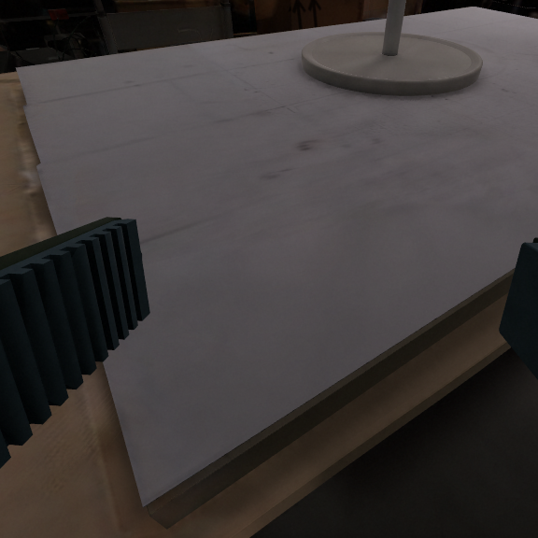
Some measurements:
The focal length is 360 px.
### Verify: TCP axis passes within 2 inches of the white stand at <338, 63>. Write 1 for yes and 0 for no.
0

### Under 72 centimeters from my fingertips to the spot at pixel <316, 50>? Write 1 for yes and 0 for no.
1

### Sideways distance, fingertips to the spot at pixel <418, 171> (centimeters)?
It comes to 6.4 centimeters right.

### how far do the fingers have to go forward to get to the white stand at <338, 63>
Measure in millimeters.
The white stand at <338, 63>: 376 millimeters.

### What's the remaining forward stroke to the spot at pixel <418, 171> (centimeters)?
Approximately 18.6 centimeters.

